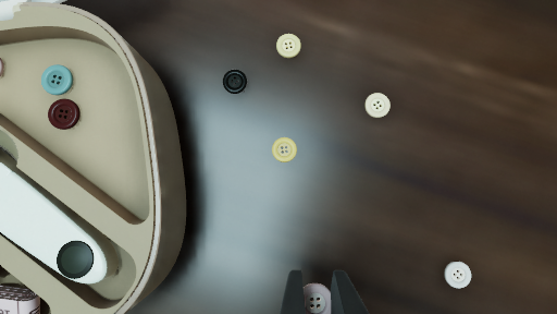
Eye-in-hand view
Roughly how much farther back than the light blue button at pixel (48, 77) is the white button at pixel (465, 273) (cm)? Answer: about 2.4 cm
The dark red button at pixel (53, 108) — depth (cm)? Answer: about 12.9 cm
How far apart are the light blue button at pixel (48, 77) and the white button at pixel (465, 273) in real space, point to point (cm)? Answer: about 18.2 cm
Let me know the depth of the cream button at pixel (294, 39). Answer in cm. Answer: about 16.5 cm
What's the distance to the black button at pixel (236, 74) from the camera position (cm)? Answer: about 16.4 cm
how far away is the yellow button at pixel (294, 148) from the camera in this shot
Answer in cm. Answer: about 16.0 cm
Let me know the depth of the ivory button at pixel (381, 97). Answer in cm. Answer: about 16.2 cm
